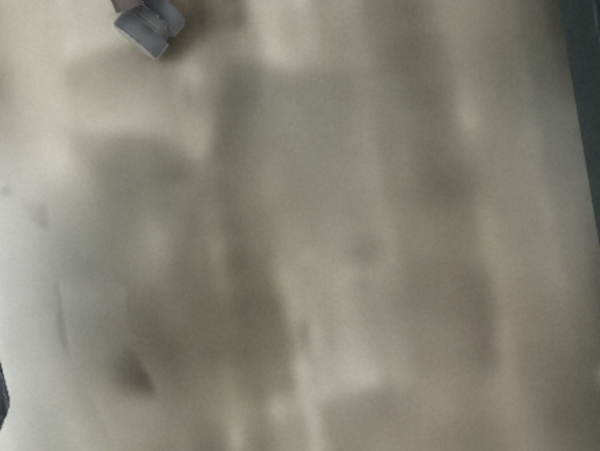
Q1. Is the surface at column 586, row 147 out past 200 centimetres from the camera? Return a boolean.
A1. false

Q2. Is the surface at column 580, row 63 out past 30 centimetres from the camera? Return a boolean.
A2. true

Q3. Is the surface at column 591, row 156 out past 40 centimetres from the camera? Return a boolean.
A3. true

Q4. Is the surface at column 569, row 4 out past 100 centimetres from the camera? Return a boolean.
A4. false

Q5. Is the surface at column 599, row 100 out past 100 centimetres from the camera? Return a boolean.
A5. false

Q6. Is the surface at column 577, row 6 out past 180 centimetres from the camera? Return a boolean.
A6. false

